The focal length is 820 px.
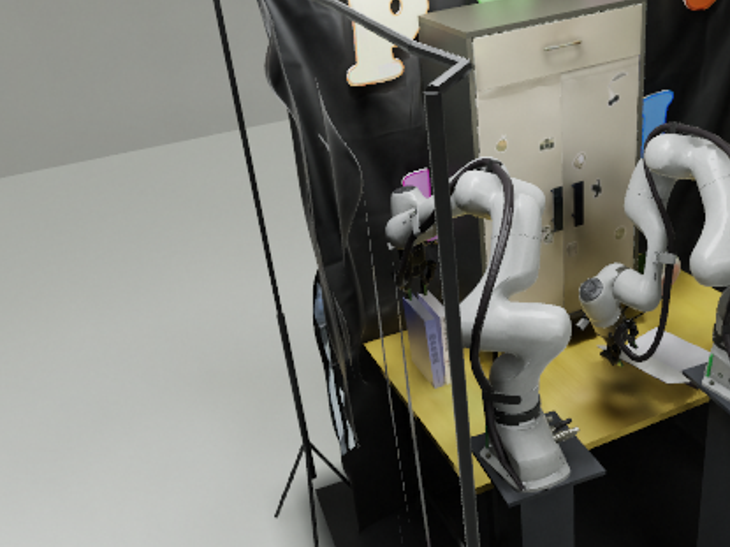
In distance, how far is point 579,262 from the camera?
8.176ft

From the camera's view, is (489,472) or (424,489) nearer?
(489,472)

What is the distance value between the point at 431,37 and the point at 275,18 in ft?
1.42

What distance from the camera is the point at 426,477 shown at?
10.193 ft

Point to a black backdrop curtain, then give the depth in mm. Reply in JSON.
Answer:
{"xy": [321, 255], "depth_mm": 2486}

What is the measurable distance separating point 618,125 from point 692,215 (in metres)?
0.95

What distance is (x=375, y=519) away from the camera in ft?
10.08

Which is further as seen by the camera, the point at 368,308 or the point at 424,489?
the point at 424,489

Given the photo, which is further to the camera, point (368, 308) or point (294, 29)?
point (368, 308)

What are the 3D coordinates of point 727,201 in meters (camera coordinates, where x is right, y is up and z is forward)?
(0.850, 0.169, 1.886)

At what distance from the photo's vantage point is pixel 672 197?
3.02 m

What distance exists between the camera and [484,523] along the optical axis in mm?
3002

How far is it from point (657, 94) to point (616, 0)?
2.278ft

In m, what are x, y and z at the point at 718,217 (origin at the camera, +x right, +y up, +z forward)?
(0.829, 0.132, 1.885)

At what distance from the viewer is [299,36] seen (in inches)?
88.46

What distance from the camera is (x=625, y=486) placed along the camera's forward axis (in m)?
3.07

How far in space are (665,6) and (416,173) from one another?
1009 millimetres

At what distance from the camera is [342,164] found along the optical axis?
70.65 inches
